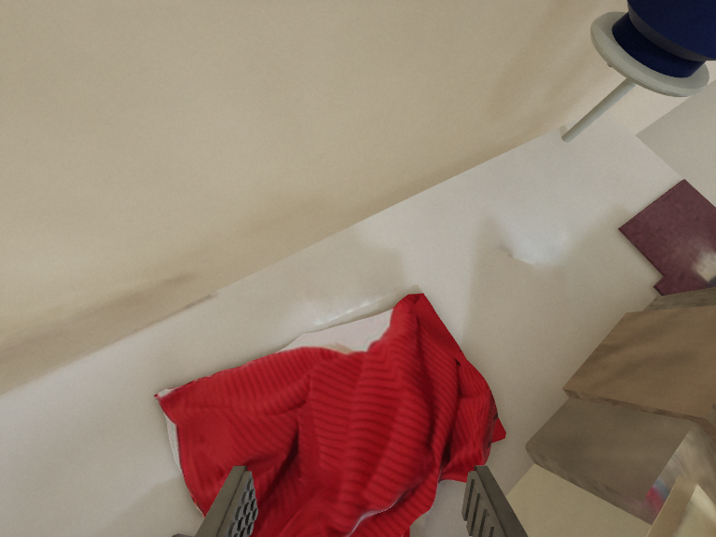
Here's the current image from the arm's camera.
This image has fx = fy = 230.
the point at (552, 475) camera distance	173 mm
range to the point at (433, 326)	200 mm
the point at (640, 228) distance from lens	296 mm
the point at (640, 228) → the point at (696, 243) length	82 mm
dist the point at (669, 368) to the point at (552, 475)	119 mm
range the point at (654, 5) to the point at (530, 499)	318 mm
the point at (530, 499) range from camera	167 mm
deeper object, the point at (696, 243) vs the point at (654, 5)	the point at (696, 243)
